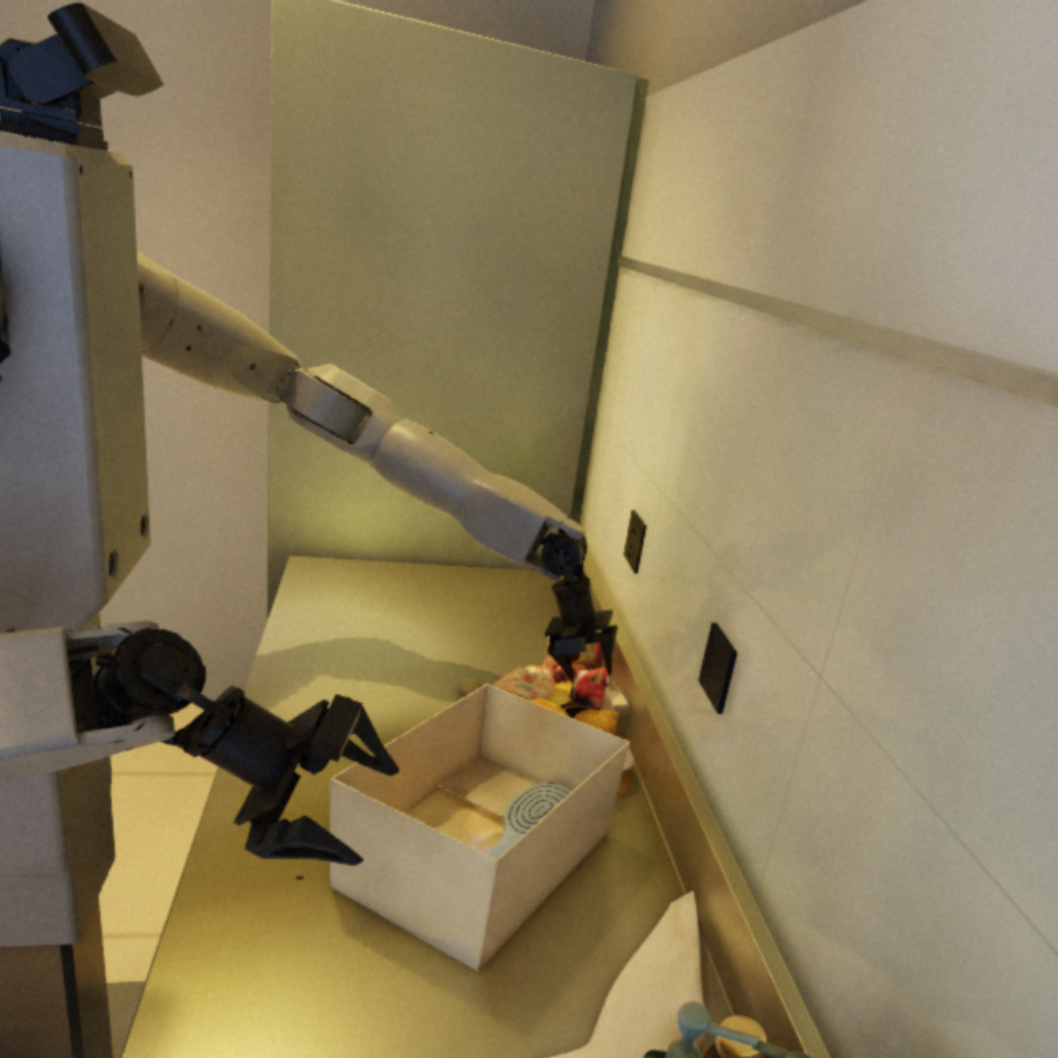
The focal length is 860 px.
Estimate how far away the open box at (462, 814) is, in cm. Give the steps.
Actual span ≈ 32.7 cm
Edge pixels: (400, 925), (528, 701)
Apparent span = √((528 − 400)² + (925 − 701)²) = 258 px
Distance from the camera = focal length × actual span ÷ apparent span = 860 × 32.7 ÷ 258 = 109.0 cm
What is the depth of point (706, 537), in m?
1.163
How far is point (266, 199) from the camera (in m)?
2.210
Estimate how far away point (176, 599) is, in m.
2.588
